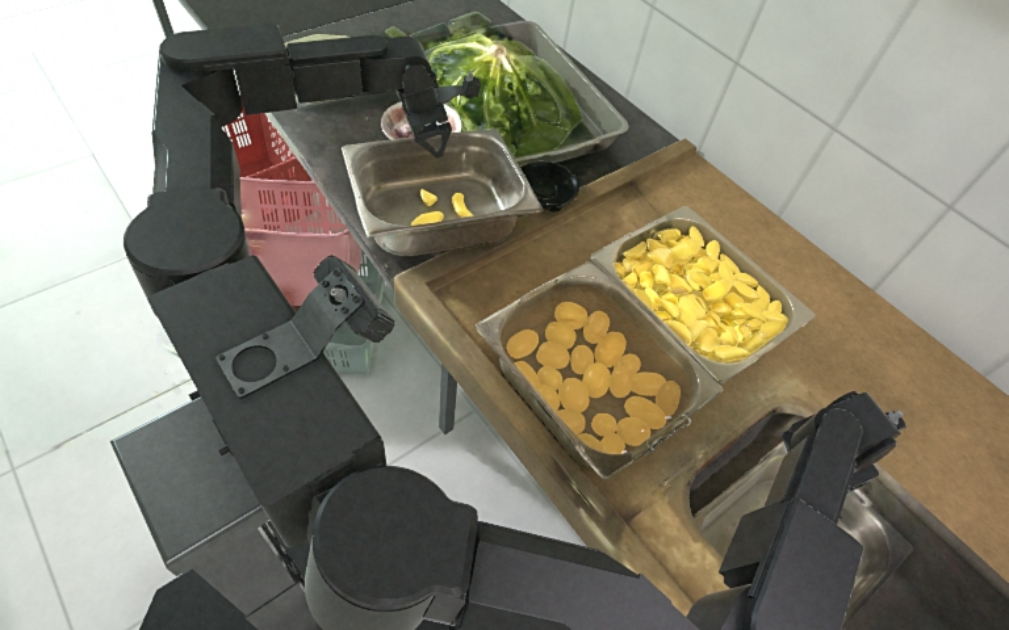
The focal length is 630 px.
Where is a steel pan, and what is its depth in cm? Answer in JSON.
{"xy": [390, 180], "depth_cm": 131.4}
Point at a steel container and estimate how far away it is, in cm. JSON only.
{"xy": [595, 410], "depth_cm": 99.5}
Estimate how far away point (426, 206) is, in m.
1.295
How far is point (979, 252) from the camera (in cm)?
111.7
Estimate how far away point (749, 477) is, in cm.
112.6
